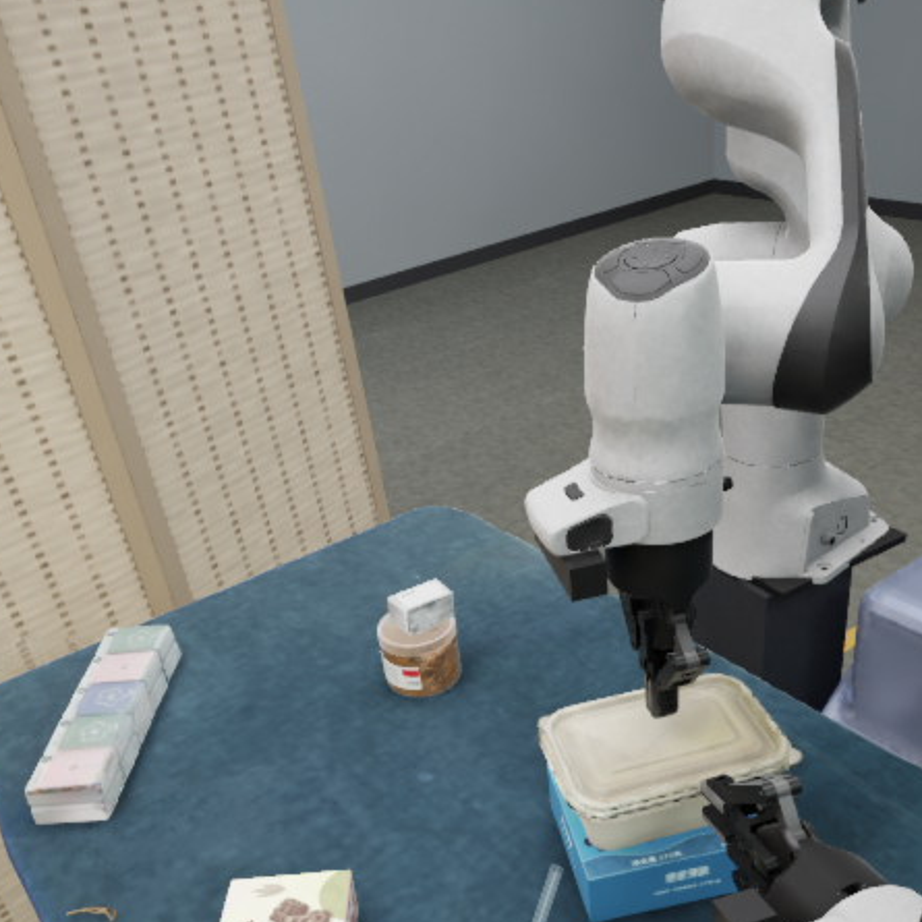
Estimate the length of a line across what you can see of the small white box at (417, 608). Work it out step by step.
True size ≈ 7.1 cm
Edge pixels: (391, 619), (453, 594)
Apparent size = √((453 - 391)² + (619 - 594)²) = 67 px
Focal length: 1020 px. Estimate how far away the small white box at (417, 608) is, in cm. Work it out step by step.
Distance = focal length × true size / apparent size = 1020 × 7.1 / 67 = 108.1 cm
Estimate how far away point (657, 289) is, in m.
0.592
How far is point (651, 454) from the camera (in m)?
0.640
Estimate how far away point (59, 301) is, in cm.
131.6
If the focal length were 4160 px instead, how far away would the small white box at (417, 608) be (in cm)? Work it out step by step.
Distance = focal length × true size / apparent size = 4160 × 7.1 / 67 = 440.8 cm
